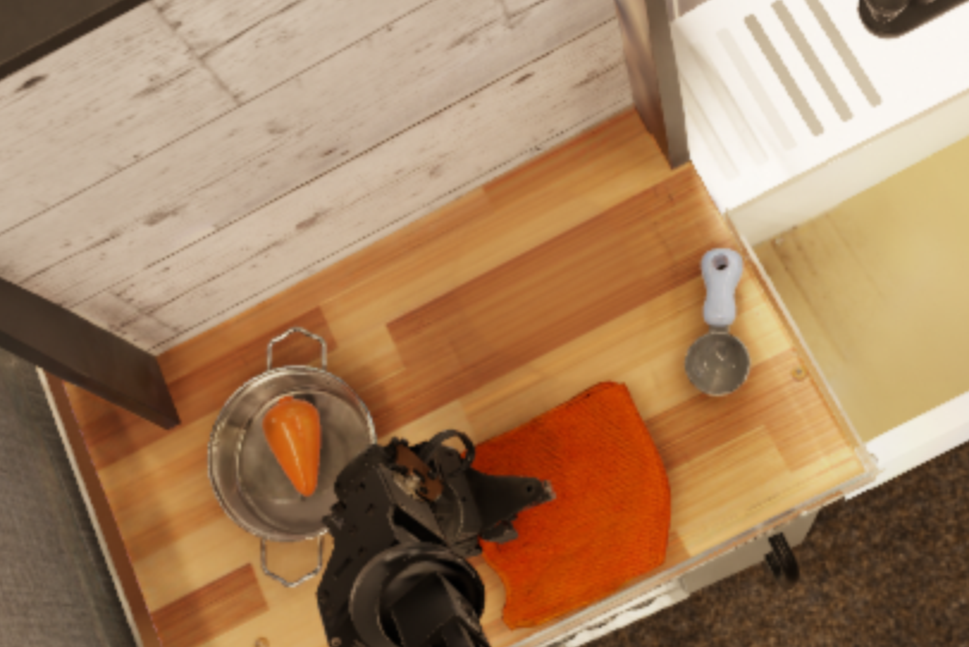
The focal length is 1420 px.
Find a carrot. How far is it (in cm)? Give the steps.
Position in the image: (299, 459)
Edge pixels: (291, 396), (291, 482)
Size in pixels = 482 - 396 = 86 px
Real size ~ 4.8 cm
Distance = focal length * real size / size in pixels = 1420 * 4.8 / 86 = 79.3 cm
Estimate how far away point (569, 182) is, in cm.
82.5
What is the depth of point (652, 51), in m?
0.677
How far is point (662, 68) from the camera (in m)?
0.696
